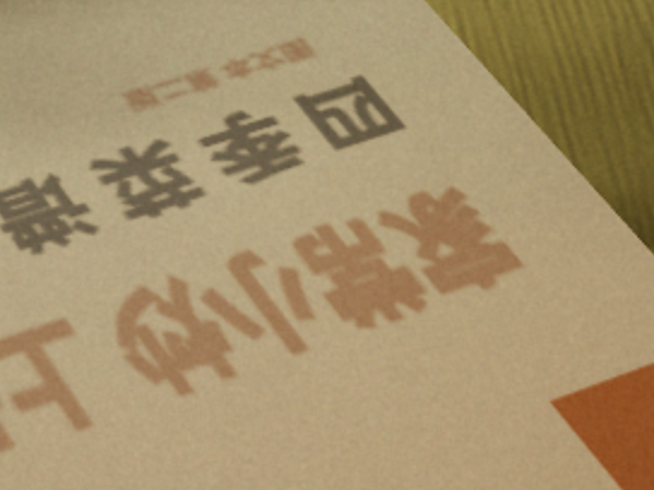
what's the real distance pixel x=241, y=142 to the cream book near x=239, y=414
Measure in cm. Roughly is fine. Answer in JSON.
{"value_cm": 7}

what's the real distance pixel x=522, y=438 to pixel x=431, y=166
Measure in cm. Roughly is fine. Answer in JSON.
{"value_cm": 7}

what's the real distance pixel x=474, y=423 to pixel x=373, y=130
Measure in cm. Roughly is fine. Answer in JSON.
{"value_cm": 8}

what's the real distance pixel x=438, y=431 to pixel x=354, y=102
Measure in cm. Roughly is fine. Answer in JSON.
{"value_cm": 9}

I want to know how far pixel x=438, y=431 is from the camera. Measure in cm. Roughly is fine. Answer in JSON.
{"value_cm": 54}

